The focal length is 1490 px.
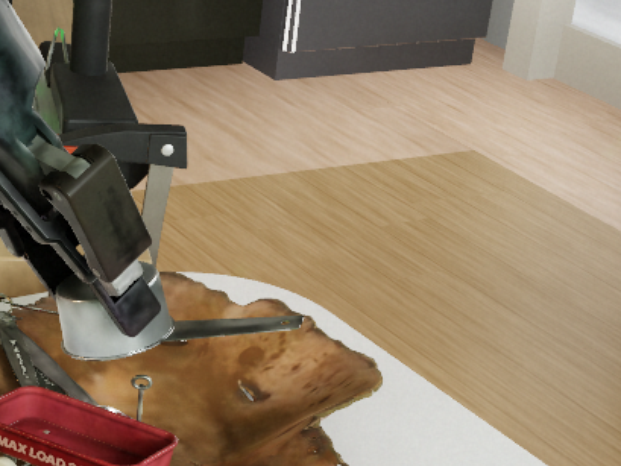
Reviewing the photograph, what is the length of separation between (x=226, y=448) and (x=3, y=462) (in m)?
0.144

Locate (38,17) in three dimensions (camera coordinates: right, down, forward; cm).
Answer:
(-29.3, -23.3, 159.9)

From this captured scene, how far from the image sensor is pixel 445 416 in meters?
0.920

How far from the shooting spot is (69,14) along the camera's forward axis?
1.626 m

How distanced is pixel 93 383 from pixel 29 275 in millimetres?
210

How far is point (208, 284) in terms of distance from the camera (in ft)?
3.458

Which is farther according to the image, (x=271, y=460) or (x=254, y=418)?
(x=254, y=418)

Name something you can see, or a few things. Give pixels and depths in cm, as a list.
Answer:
- silver spoon (35, 363): 83.5 cm
- toy cart (3, 427): 73.0 cm

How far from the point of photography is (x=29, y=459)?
731mm

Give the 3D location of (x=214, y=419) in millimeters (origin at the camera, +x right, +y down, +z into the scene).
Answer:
(-55, 108, 857)

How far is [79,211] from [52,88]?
66.5cm

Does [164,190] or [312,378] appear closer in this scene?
[312,378]

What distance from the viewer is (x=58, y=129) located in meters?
1.169

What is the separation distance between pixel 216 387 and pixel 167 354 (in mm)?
36

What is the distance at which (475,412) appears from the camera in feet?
8.029

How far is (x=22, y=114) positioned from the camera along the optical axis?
0.609 m

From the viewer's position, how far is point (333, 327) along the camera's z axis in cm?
101.6

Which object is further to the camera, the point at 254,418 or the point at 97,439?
the point at 254,418
